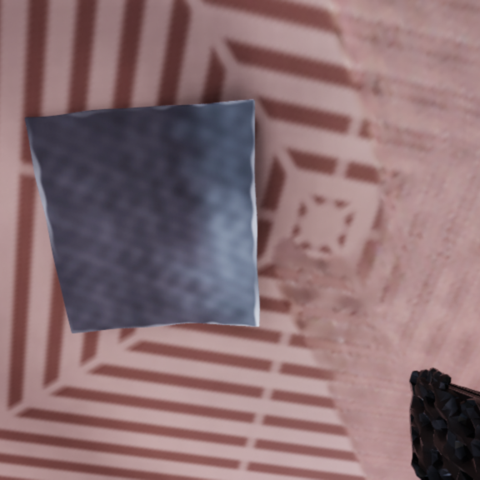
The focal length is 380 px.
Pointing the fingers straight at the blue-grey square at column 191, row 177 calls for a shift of 0.2 centimetres to the right and 4.1 centimetres up.
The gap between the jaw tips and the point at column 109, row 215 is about 6.6 centimetres.
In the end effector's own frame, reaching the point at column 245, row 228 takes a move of 1.9 centimetres to the right, 2.5 centimetres up and 5.0 centimetres forward.
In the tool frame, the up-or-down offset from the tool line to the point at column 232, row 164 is 4.6 centimetres up.
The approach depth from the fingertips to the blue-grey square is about 5.2 centimetres.
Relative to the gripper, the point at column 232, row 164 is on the right.
